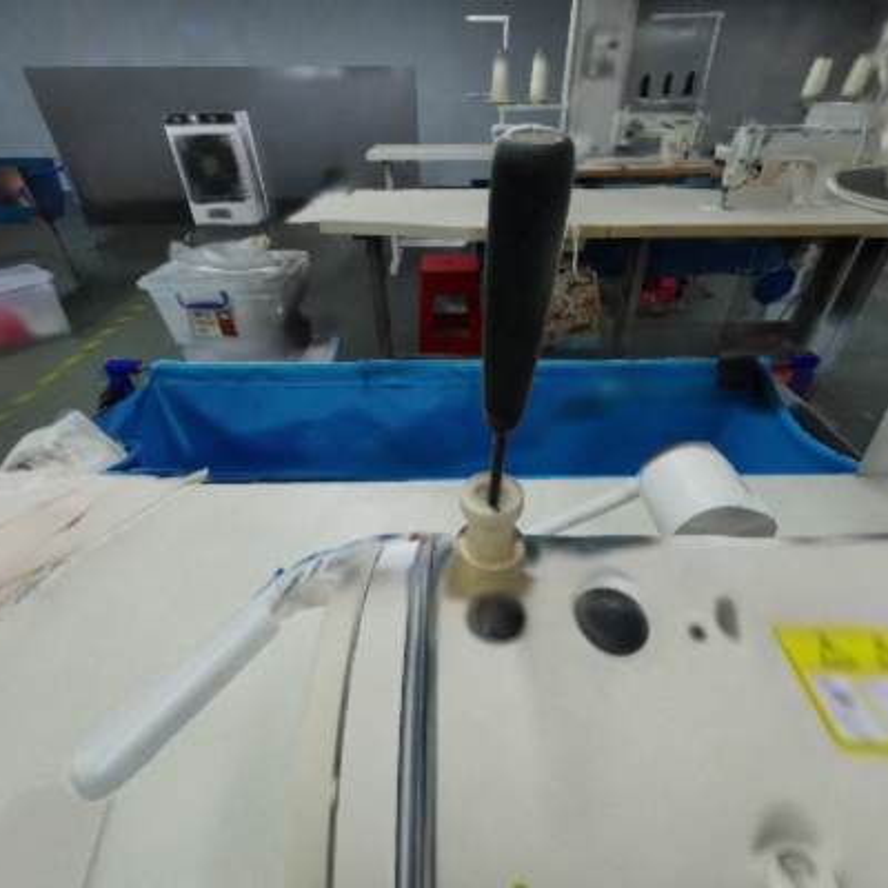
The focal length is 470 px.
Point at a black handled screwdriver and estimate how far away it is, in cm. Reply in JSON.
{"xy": [529, 283], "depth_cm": 6.7}
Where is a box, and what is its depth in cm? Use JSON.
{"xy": [236, 323], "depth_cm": 154.2}
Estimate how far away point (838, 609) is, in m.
0.128
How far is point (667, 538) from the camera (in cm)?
14.4
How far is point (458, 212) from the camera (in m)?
1.587
